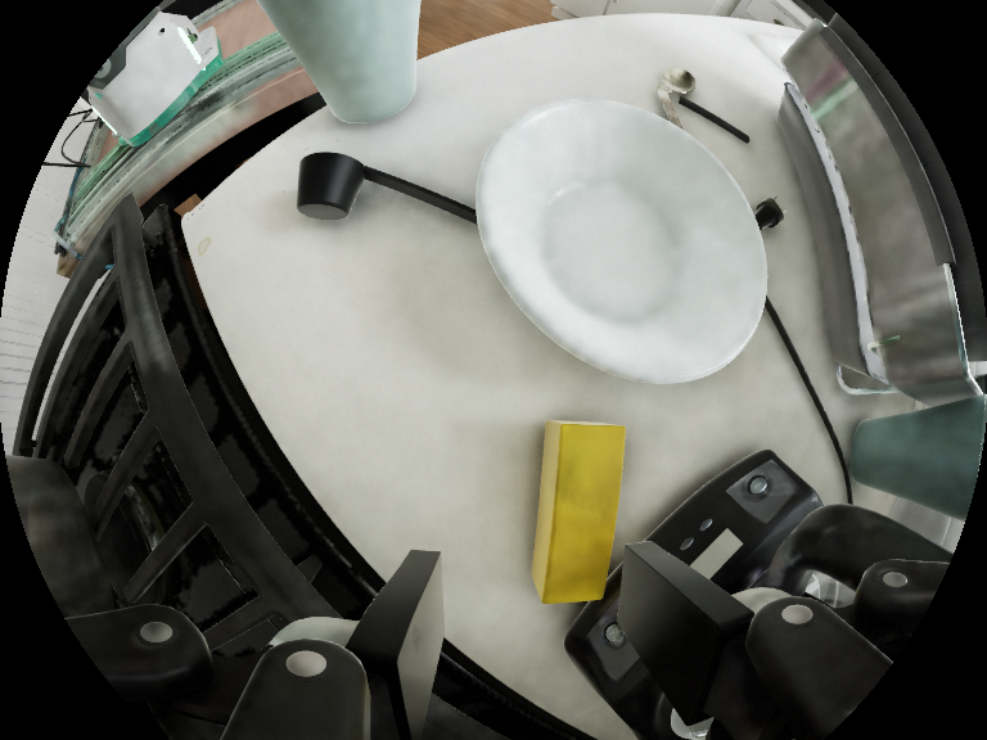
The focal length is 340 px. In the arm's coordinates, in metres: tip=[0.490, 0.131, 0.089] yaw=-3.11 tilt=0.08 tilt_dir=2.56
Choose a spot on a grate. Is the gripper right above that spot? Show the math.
Grate: pixel (186, 454)
Going straight down, the gripper lands at: (501, 494)
Gap right in the image ≈ -0.139 m
Gap up in the image ≈ 0.015 m
Image right, in the arm's axes = (cos(yaw), sin(yaw)) = (cos(-3.11), sin(-3.11)) = (-1.000, -0.032)
Image up, in the arm's axes = (-sin(yaw), cos(yaw)) = (0.032, -1.000)
Move = gap right × image right + gap up × image up = -0.139 × (-1.000, -0.032) + 0.015 × (0.032, -1.000) = (0.139, -0.011) m
New position = tip + move = (0.490, 0.131) + (0.139, -0.011) = (0.629, 0.120) m
Length of the move = √(0.139² + (-0.011)²) = 0.139 m
Lined up (within 0.02 m)? 0.139 ≥ 0.02, so no
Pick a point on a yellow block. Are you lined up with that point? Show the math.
Yellow block: pixel (569, 509)
Going straight down, the gripper lands at: (501, 494)
Gap right in the image ≈ 0.023 m
Gap up in the image ≈ 0.000 m
Image right, in the arm's axes = (cos(yaw), sin(yaw)) = (cos(-3.11), sin(-3.11)) = (-1.000, -0.032)
Image up, in the arm's axes = (-sin(yaw), cos(yaw)) = (0.032, -1.000)
Move = gap right × image right + gap up × image up = 0.023 × (-1.000, -0.032) + 0.000 × (0.032, -1.000) = (-0.023, -0.001) m
New position = tip + move = (0.490, 0.131) + (-0.023, -0.001) = (0.467, 0.130) m
Length of the move = √((-0.023)² + (-0.001)²) = 0.023 m
Lined up (within 0.02 m)? 0.023 ≥ 0.02, so no
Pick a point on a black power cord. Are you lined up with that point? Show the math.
Black power cord: pixel (778, 325)
Going straight down, the gripper lands at: (501, 494)
Gap right in the image ≈ 0.176 m
Gap up in the image ≈ 0.085 m
Image right, in the arm's axes = (cos(yaw), sin(yaw)) = (cos(-3.11), sin(-3.11)) = (-1.000, -0.032)
Image up, in the arm's axes = (-sin(yaw), cos(yaw)) = (0.032, -1.000)
Move = gap right × image right + gap up × image up = 0.176 × (-1.000, -0.032) + 0.085 × (0.032, -1.000) = (-0.173, -0.091) m
New position = tip + move = (0.490, 0.131) + (-0.173, -0.091) = (0.317, 0.040) m
Length of the move = √((-0.173)² + (-0.091)²) = 0.195 m
Lined up (within 0.02 m)? 0.195 ≥ 0.02, so no
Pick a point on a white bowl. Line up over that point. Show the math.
White bowl: pixel (632, 270)
Going straight down, the gripper lands at: (501, 494)
Gap right in the image ≈ 0.065 m
Gap up in the image ≈ 0.106 m
Image right, in the arm's axes = (cos(yaw), sin(yaw)) = (cos(-3.11), sin(-3.11)) = (-1.000, -0.032)
Image up, in the arm's axes = (-sin(yaw), cos(yaw)) = (0.032, -1.000)
Move = gap right × image right + gap up × image up = 0.065 × (-1.000, -0.032) + 0.106 × (0.032, -1.000) = (-0.062, -0.108) m
New position = tip + move = (0.490, 0.131) + (-0.062, -0.108) = (0.428, 0.023) m
Length of the move = √((-0.062)² + (-0.108)²) = 0.125 m
Lined up to begin with (within 0.02 m)? 0.125 ≥ 0.02, so no
